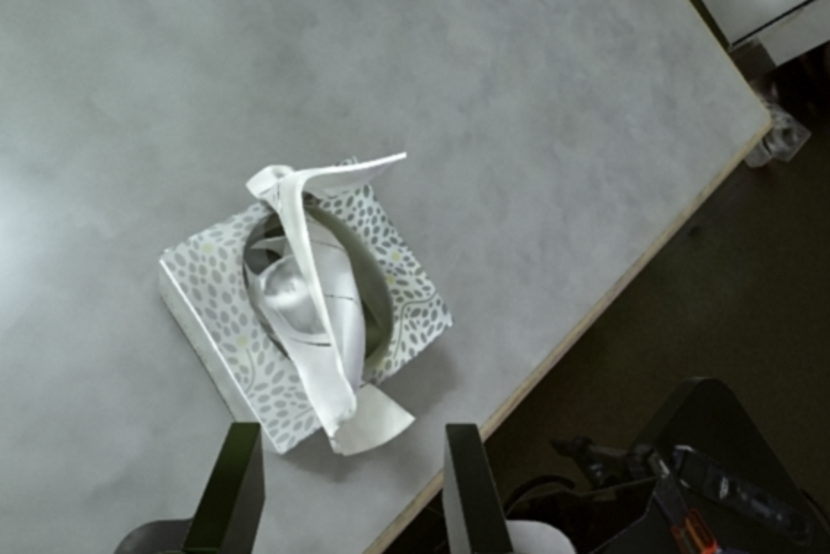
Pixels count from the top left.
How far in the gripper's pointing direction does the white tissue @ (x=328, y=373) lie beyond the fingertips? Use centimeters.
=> about 8.0 cm
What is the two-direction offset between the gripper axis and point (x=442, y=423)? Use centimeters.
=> right: 5.8 cm; down: 15.9 cm
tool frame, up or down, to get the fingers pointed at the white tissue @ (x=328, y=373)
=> down
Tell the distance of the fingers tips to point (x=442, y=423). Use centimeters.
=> about 30.4 cm
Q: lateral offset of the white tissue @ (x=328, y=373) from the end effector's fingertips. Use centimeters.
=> left: 1.3 cm
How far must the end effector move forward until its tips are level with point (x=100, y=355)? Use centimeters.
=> about 20.0 cm
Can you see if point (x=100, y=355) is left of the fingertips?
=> yes
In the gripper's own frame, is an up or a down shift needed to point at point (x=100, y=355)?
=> down
